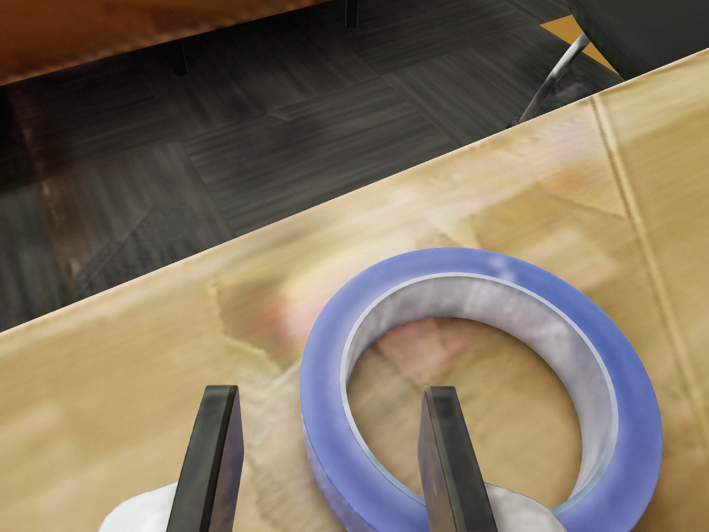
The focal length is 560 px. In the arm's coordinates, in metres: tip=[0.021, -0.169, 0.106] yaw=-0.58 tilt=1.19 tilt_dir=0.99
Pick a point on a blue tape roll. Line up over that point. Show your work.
Blue tape roll: at (612, 362)
Going straight down, the gripper lands at: (330, 460)
Offset right in the image ≈ 0.085 m
Offset up in the image ≈ 0.029 m
Image right, in the arm's axes = (cos(yaw), sin(yaw)) = (cos(-0.58), sin(-0.58)) = (0.836, -0.548)
Image up, in the arm's axes = (-sin(yaw), cos(yaw)) = (0.548, 0.836)
Move = offset right * image right + offset up * image up = 0.085 * (0.836, -0.548) + 0.029 * (0.548, 0.836) = (0.087, -0.022) m
New position = tip + move = (0.021, -0.169) + (0.087, -0.022) = (0.108, -0.191) m
Distance to move = sqrt(0.087^2 + (-0.022)^2) = 0.090 m
Lined up before moving (within 0.02 m)? 0.090 >= 0.02, so no
